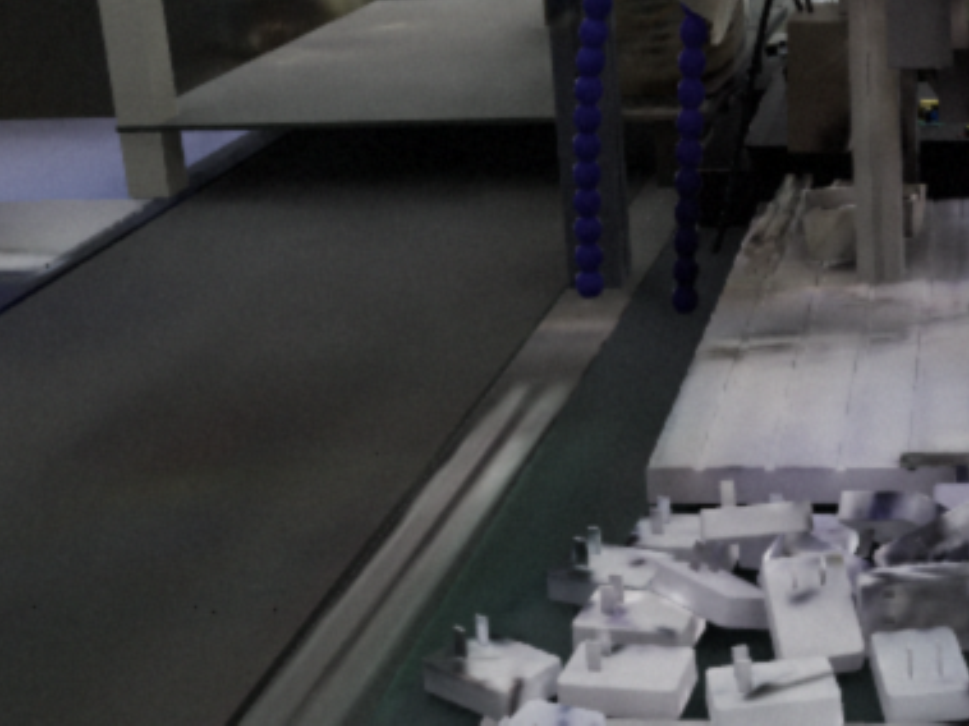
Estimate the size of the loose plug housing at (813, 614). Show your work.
True size ≈ 3.8 cm
Opposite edges: (769, 623), (853, 607)
Size in the image = sqrt((853 - 769)^2 + (623 - 607)^2) = 86 px
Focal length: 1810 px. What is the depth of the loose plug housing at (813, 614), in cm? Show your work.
Depth = focal length * true size / size in the image = 1810 * 3.8 / 86 = 80.0 cm
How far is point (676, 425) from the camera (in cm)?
99.3
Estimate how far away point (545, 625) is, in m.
0.852
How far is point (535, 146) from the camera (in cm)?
180.9
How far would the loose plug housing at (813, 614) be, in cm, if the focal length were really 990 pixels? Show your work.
Depth = focal length * true size / size in the image = 990 * 3.8 / 86 = 43.7 cm
